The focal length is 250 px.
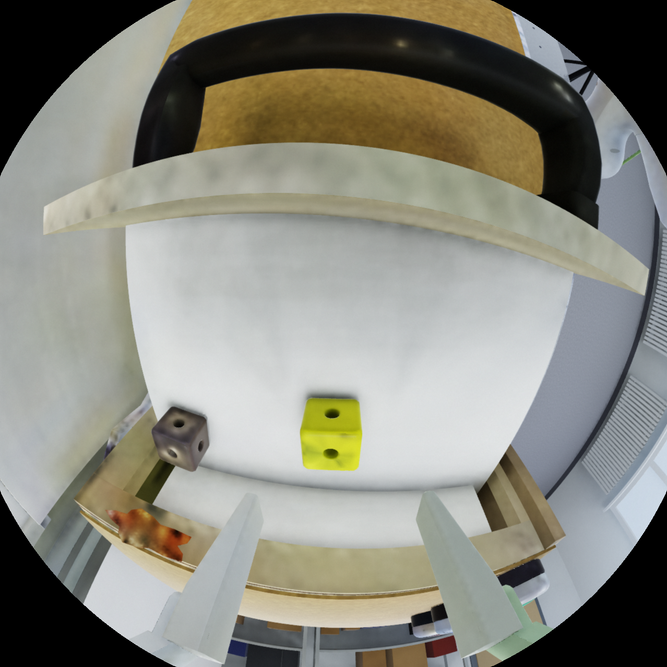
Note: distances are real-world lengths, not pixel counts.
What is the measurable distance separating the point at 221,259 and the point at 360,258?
0.259 feet

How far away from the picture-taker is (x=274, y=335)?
0.148 metres

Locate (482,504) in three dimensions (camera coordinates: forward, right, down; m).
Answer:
(0.215, 0.175, 0.201)

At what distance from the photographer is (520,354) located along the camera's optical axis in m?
0.147

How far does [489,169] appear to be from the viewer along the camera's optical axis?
19.1 centimetres

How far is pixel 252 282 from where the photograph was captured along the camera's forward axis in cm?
13.7

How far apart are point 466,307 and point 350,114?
0.207 meters

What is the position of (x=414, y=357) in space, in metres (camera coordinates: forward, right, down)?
(0.150, 0.050, 0.015)

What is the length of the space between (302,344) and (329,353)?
1.6cm

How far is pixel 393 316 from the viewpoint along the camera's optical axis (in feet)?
0.463

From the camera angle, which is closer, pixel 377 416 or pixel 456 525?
pixel 456 525

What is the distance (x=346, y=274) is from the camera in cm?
13.4

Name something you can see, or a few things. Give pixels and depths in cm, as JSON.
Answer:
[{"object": "dark block", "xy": [190, 433], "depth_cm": 15.2}, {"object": "yellow block", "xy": [330, 425], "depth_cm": 13.5}]

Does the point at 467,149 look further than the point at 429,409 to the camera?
Yes

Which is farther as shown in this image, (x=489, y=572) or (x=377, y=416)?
(x=377, y=416)

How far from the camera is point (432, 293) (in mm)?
136

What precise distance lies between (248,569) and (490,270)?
18.6 cm

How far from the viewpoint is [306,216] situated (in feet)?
0.405
